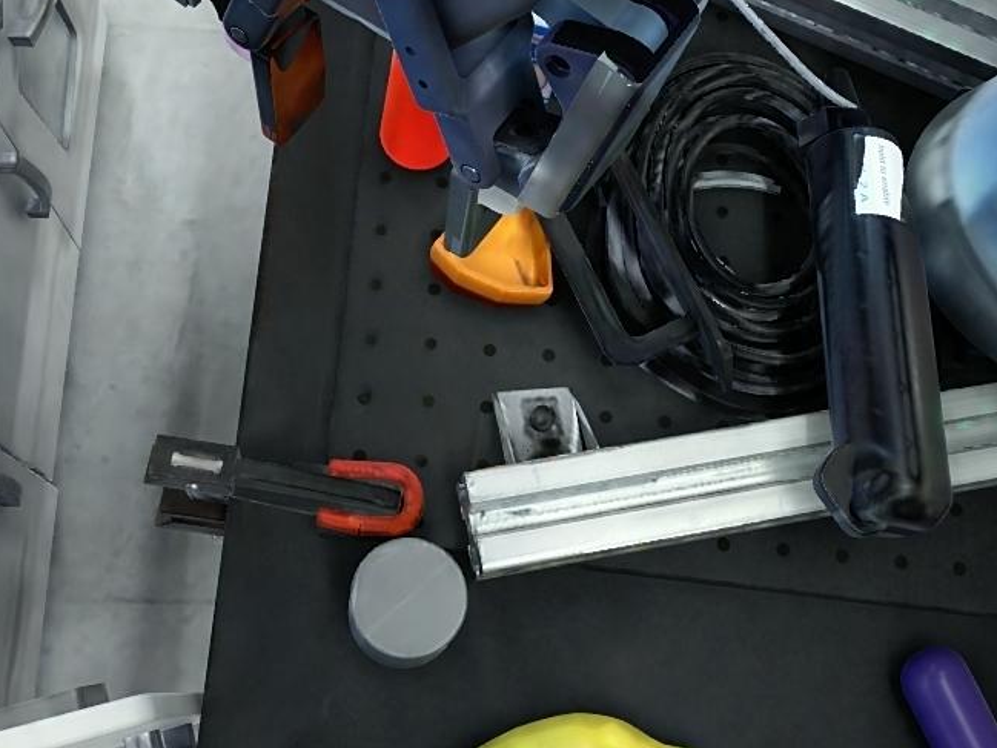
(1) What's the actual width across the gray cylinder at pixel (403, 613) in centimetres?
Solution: 4.3 cm
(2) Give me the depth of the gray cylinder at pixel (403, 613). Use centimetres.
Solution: 45.8 cm
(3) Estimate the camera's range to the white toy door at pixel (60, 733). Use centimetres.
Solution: 36.7 cm
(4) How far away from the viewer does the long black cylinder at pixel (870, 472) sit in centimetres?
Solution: 46.1 cm
